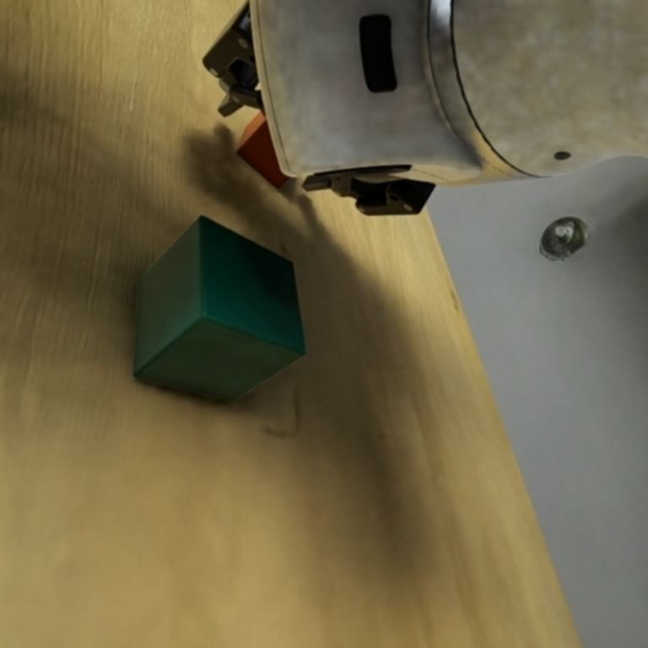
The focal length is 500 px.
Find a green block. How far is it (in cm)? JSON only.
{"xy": [248, 307], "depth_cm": 19.3}
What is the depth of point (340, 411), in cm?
28.9
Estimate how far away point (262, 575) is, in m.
0.200
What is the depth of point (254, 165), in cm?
34.9
